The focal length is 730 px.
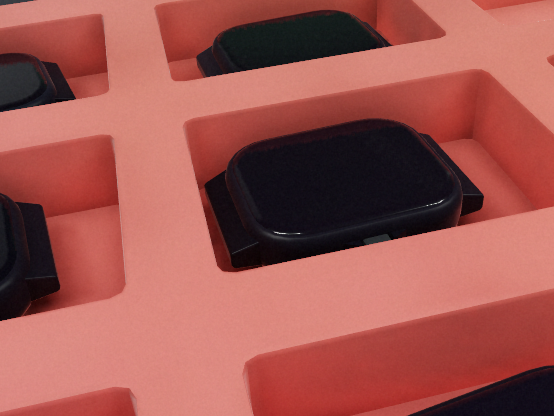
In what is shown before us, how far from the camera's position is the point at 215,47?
0.23m

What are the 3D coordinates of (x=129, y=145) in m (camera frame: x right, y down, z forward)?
(-0.035, -0.015, 0.172)

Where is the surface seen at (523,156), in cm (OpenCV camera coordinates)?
(6.1, -1.3, 18.2)

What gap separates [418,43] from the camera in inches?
8.13

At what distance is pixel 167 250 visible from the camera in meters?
0.14

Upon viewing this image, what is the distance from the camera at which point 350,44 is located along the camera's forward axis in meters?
0.23

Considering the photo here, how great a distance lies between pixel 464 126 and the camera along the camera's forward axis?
0.20 metres

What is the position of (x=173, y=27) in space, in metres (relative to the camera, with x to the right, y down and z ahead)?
(-0.036, -0.063, 0.249)

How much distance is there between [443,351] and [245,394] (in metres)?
0.04

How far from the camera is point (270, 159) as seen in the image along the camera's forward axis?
17.7cm

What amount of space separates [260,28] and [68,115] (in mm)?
80

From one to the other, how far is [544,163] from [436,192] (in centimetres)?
3.0

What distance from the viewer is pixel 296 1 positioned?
0.834 feet

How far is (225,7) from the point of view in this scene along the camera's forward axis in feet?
0.82

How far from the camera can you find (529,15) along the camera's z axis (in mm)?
269
